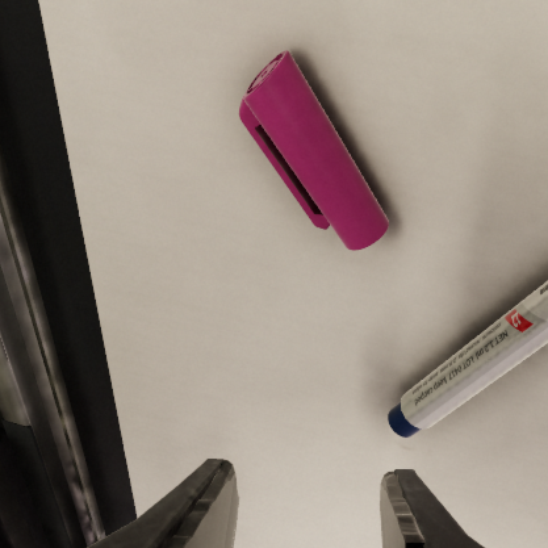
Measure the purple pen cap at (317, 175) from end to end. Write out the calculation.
Actual size ≈ 4.1 cm
Edge pixels: (257, 73), (361, 249)
Size in pixels = √((361 − 257)² + (249 − 73)²) = 204 px
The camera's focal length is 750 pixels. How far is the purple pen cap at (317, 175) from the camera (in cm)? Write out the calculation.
Depth = focal length × actual size ÷ size in pixels = 750 × 4.1 ÷ 204 = 15.1 cm
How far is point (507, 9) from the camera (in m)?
0.126
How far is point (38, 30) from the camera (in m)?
0.182
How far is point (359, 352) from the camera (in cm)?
19.5
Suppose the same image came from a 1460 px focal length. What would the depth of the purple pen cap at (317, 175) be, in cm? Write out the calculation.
Depth = focal length × actual size ÷ size in pixels = 1460 × 4.1 ÷ 204 = 29.3 cm
